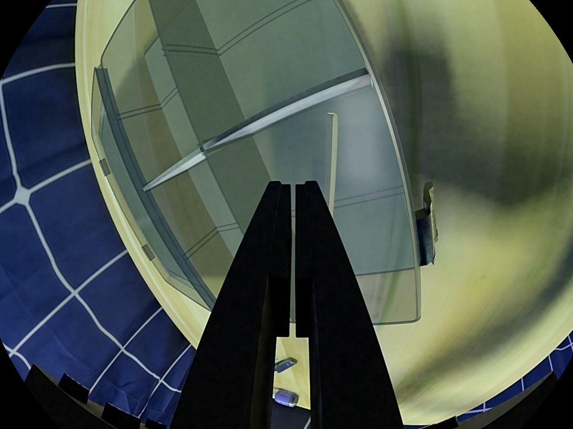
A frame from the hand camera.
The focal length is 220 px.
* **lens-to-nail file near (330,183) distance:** 8.7 cm.
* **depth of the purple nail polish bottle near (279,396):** 31.4 cm.
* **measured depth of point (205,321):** 27.2 cm.
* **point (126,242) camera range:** 27.0 cm.
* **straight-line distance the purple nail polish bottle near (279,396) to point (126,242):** 38.1 cm.
